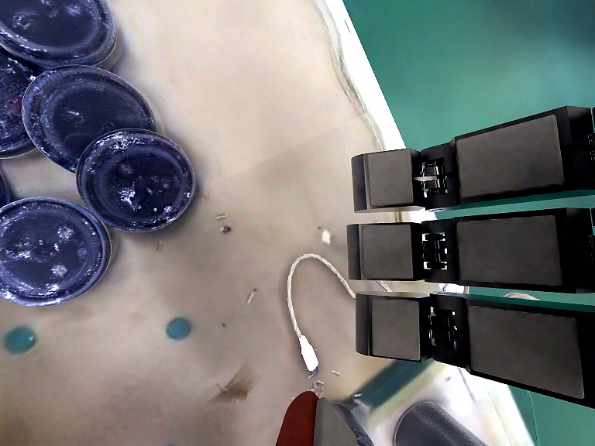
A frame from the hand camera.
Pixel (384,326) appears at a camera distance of 5.0 inches.
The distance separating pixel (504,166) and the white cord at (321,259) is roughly 5.7 inches.
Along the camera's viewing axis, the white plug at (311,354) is 8.7 inches out.
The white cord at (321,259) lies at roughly 9.0 inches from the camera.
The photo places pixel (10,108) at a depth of 6.1 inches.
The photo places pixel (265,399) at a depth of 8.7 inches.
